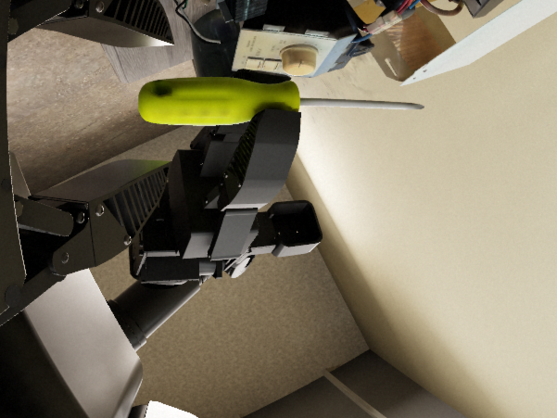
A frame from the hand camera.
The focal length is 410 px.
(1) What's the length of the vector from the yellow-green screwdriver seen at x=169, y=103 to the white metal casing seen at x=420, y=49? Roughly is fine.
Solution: 0.61 m
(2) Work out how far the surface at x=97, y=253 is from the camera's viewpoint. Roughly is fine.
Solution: 0.13 m
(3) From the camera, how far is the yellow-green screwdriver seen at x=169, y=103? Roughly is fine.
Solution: 0.20 m
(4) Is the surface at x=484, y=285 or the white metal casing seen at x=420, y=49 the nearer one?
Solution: The white metal casing seen at x=420, y=49
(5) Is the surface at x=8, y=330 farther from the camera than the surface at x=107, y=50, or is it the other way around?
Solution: The surface at x=107, y=50
